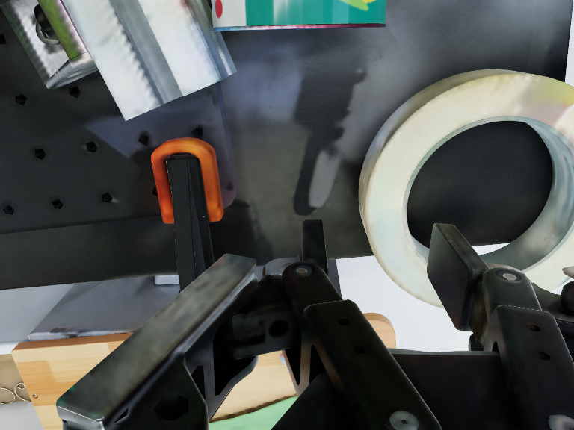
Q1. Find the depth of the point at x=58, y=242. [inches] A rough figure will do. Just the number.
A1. 10

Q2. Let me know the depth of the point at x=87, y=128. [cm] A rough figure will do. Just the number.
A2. 21

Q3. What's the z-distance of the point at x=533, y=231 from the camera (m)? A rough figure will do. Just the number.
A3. 0.23

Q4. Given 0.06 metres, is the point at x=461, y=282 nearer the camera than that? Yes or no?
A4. No

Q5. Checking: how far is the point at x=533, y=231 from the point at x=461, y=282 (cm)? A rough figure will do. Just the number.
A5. 12

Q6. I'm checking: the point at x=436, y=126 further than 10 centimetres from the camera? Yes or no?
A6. Yes

